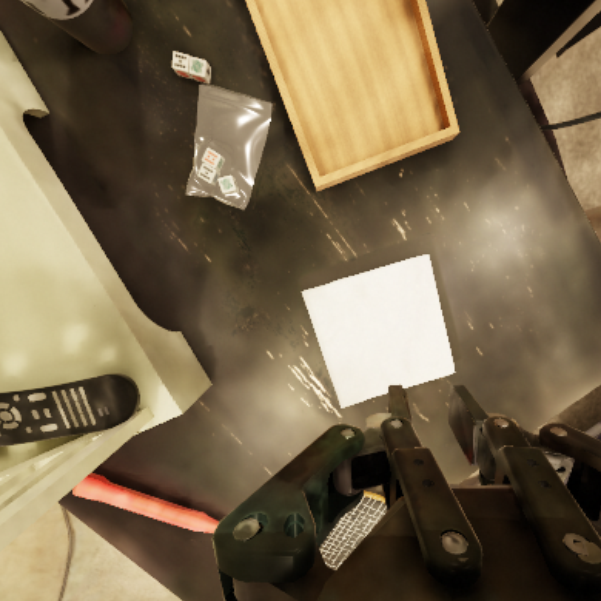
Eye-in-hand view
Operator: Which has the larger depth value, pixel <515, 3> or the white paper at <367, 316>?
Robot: From the camera's viewpoint, the farther of pixel <515, 3> and the white paper at <367, 316> is pixel <515, 3>.
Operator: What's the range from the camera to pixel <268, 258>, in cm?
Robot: In camera coordinates, pixel <268, 258> has a depth of 43.3 cm.
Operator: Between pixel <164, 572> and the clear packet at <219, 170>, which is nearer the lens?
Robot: In the comparison between the clear packet at <219, 170> and pixel <164, 572>, the closer to the camera is the clear packet at <219, 170>.
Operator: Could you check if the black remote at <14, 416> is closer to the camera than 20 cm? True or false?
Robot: false
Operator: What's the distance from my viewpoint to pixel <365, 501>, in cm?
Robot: The estimated depth of pixel <365, 501> from the camera is 45.2 cm.
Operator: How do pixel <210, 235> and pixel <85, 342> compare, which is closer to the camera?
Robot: Comparing how far pixel <210, 235> and pixel <85, 342> are from the camera, the nearer is pixel <85, 342>.
